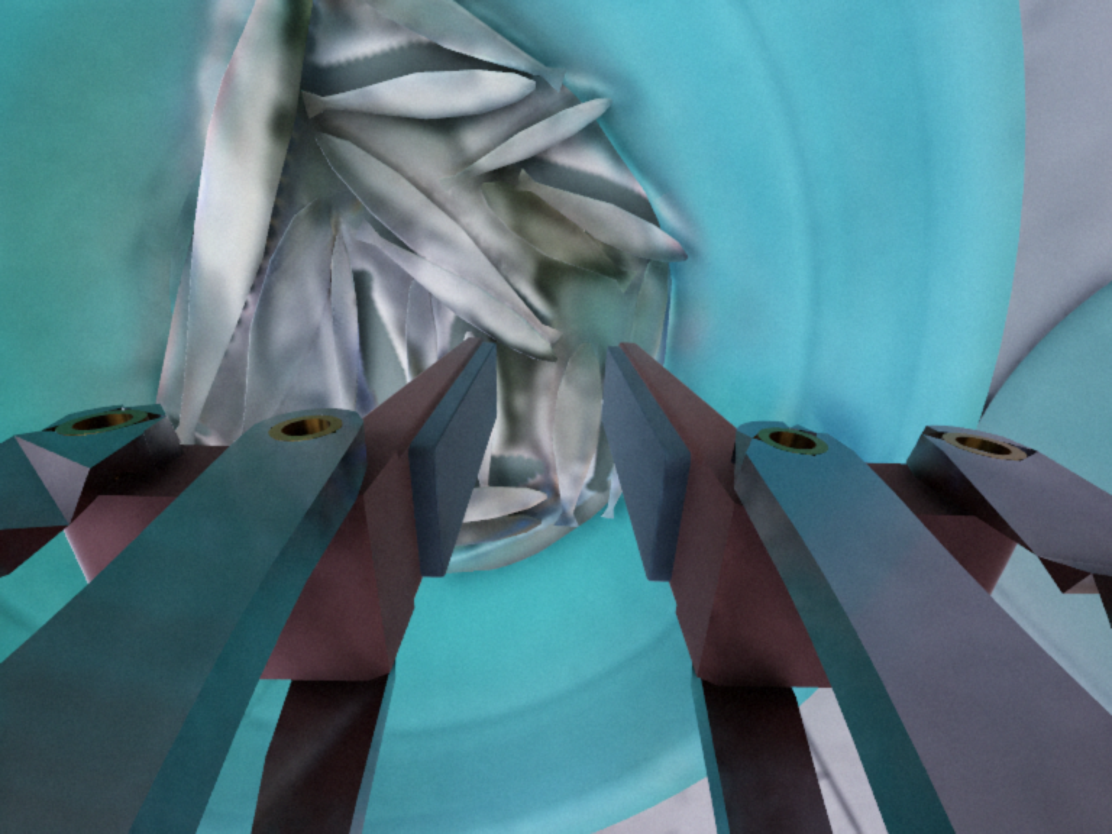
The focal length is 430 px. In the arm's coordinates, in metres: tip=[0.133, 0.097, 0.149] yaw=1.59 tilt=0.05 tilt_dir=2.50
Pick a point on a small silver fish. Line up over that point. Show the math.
Small silver fish: pixel (228, 225)
Where the gripper would land: (546, 344)
Error right in the picture ≈ -0.102 m
Error up in the picture ≈ 0.037 m
Picture right, in the arm's axes = (cos(yaw), sin(yaw)) = (cos(1.59), sin(1.59)) = (-0.019, 1.000)
Picture up, in the arm's axes = (-sin(yaw), cos(yaw)) = (-1.000, -0.019)
Move = error right × picture right + error up × picture up = -0.102 × (-0.019, 1.000) + 0.037 × (-1.000, -0.019) = (-0.035, -0.103) m
Goal = tip + move = (0.133, 0.097) + (-0.035, -0.103) = (0.098, -0.006) m
Length of the move = √((-0.035)² + (-0.103)²) = 0.109 m
Lined up before the move (within 0.02 m)? 0.109 ≥ 0.02, so no
